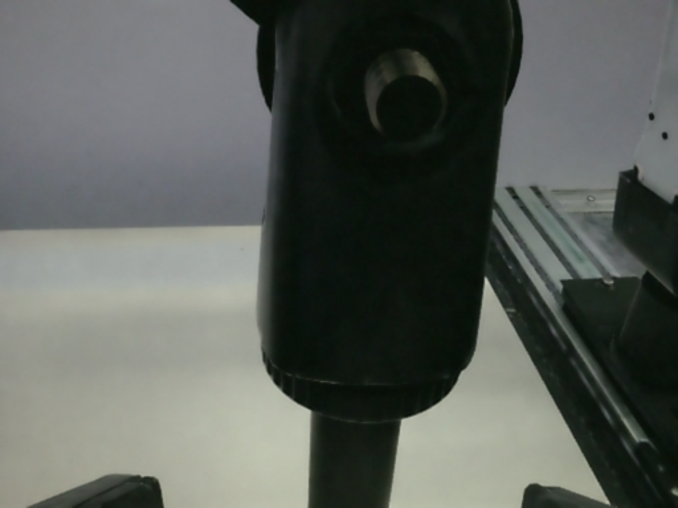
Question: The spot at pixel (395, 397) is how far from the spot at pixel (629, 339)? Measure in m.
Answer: 0.440 meters

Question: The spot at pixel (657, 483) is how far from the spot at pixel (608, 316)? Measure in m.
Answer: 0.140 meters

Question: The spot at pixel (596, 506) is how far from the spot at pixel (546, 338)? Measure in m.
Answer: 0.468 meters

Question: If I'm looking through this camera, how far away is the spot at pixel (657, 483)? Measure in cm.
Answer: 39.5 centimeters

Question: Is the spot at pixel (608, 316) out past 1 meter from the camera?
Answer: no

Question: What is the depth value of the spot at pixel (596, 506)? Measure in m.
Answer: 0.081 meters

